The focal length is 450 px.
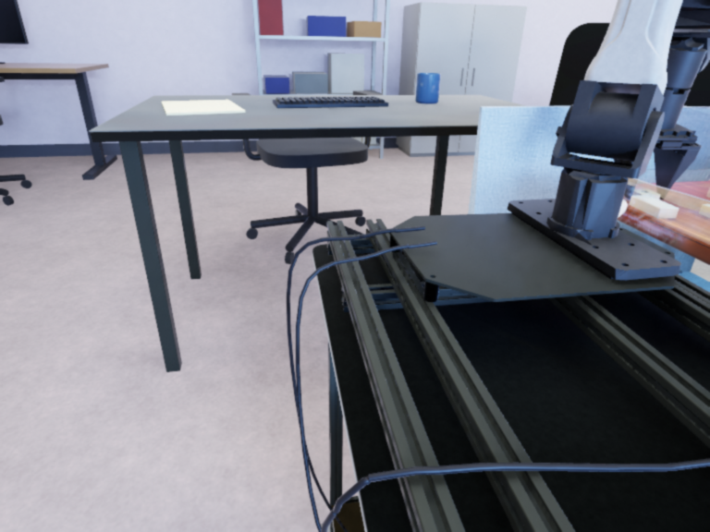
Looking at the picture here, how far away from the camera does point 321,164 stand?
1.938m

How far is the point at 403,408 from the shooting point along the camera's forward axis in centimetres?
29.3

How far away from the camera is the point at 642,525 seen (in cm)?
26.1

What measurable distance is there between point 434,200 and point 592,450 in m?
1.720

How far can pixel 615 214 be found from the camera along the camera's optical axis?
45.6 centimetres

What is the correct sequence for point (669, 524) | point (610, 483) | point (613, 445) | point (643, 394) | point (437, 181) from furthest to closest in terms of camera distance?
point (437, 181) → point (643, 394) → point (613, 445) → point (610, 483) → point (669, 524)

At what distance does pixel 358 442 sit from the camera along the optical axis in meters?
0.311

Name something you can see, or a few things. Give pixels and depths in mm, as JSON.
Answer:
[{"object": "desk mug", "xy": [427, 94], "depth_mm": 1544}, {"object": "computer keyboard", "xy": [351, 101], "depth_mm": 1447}]

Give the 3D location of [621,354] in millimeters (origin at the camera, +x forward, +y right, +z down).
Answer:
(363, 214, 71)

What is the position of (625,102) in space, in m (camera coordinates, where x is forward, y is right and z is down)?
(0.428, 0.255, -0.155)

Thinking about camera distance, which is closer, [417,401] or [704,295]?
[417,401]

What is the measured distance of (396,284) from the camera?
0.462 m

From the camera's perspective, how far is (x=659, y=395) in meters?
0.322

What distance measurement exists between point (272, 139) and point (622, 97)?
75.52 inches

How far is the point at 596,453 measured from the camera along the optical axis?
0.306 metres

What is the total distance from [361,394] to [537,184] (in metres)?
0.734

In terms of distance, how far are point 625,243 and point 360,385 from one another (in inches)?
11.94

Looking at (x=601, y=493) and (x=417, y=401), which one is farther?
(x=417, y=401)
